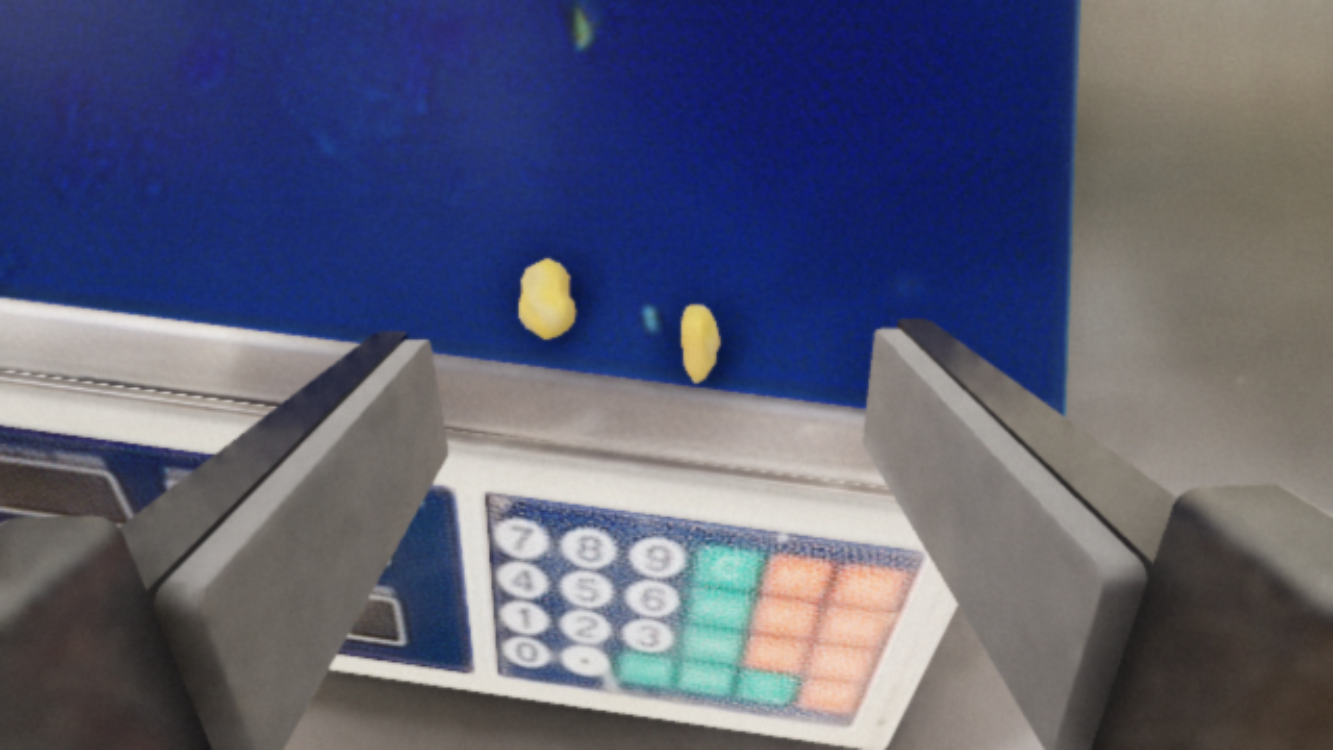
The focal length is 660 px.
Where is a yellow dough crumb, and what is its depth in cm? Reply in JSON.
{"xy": [544, 315], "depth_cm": 12.6}
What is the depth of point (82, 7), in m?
0.14
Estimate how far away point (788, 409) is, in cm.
13.0
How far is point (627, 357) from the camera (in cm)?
13.0
